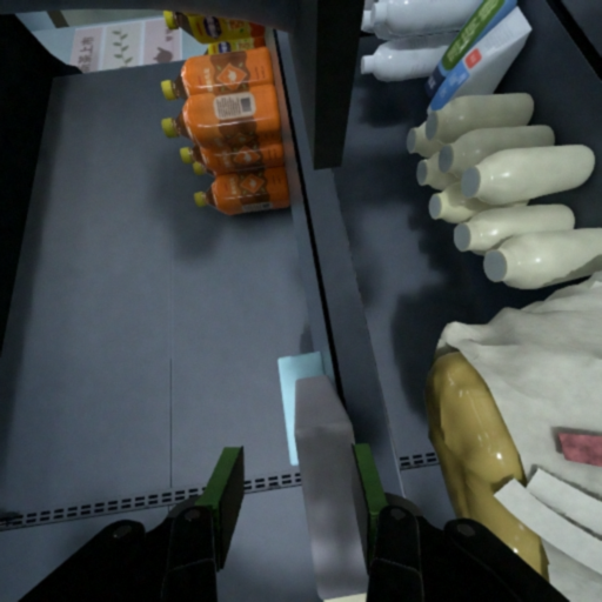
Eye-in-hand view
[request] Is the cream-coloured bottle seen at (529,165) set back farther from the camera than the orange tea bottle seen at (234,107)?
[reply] no
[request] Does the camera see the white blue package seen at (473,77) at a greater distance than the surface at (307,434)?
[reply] yes
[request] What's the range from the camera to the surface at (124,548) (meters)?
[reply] 0.077 meters
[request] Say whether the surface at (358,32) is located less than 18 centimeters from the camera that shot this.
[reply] yes
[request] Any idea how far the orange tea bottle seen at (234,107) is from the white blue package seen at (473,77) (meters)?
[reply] 0.402 meters
